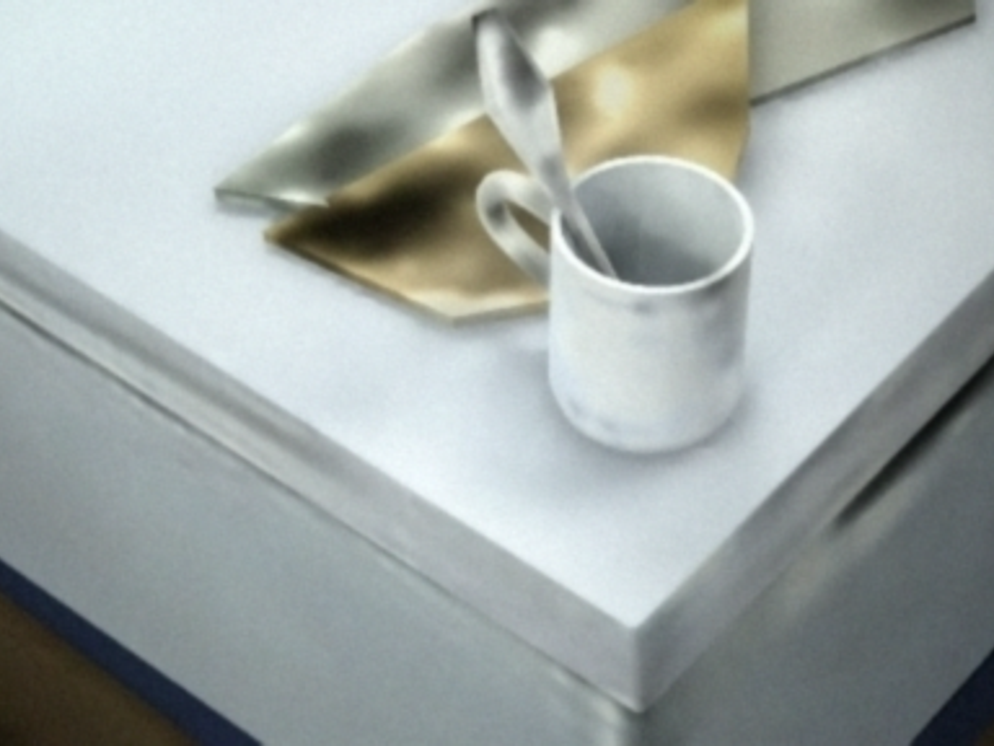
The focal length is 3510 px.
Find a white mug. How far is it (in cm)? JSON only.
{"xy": [671, 249], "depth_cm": 123.0}
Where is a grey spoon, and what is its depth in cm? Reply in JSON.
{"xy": [537, 146], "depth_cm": 117.9}
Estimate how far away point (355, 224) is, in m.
1.29
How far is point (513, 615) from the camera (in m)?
1.22
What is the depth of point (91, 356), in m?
1.34
